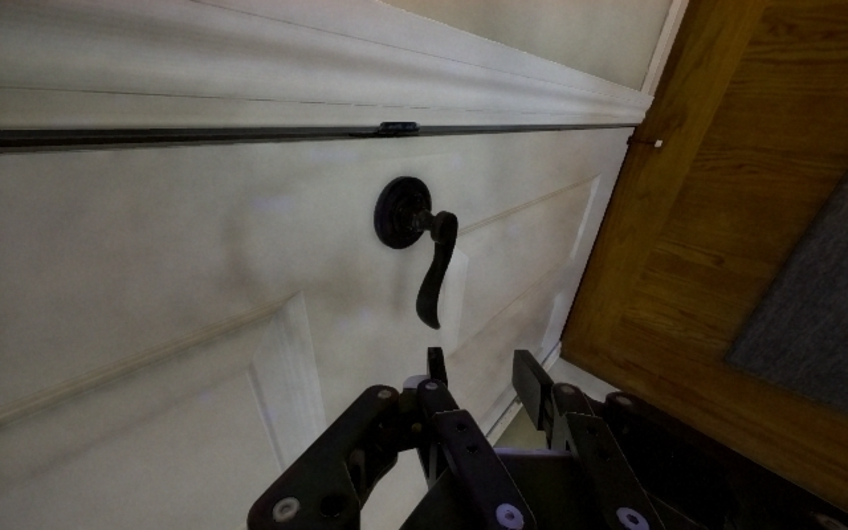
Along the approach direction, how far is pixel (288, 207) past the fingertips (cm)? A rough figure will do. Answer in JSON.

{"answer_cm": 4}

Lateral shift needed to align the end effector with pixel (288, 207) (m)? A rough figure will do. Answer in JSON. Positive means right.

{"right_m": -0.12}

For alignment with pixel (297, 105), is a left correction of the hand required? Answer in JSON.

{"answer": true}

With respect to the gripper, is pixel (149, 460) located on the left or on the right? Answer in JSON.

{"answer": "left"}

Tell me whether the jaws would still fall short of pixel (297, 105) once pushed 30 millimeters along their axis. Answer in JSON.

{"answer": false}

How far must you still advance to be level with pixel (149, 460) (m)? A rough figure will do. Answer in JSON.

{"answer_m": 0.01}

